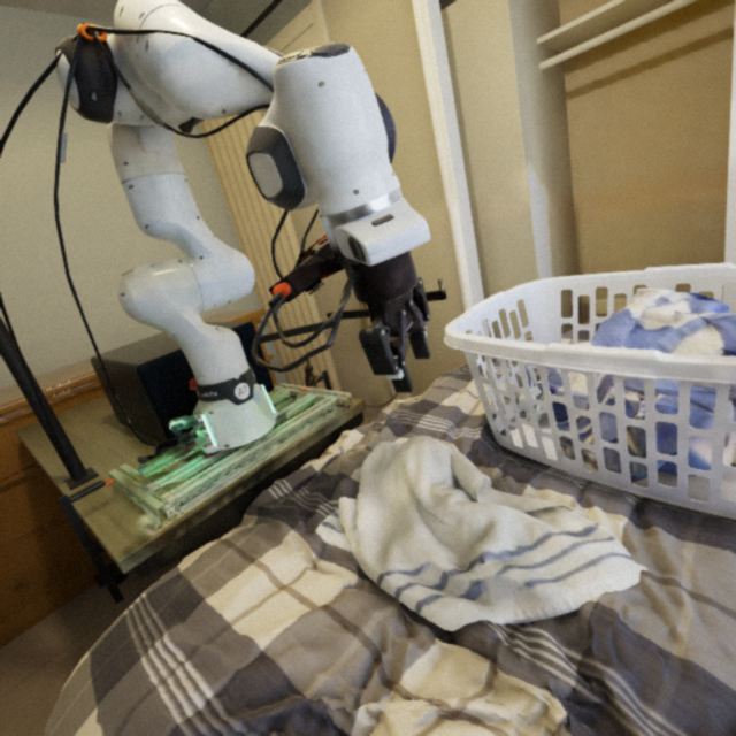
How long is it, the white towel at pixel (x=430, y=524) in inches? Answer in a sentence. From one end to the other, the white towel at pixel (x=430, y=524) is roughly 13.8 inches.
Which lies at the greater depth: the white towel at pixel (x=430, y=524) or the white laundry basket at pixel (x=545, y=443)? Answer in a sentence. Of the two, the white towel at pixel (x=430, y=524) and the white laundry basket at pixel (x=545, y=443), the farther is the white laundry basket.
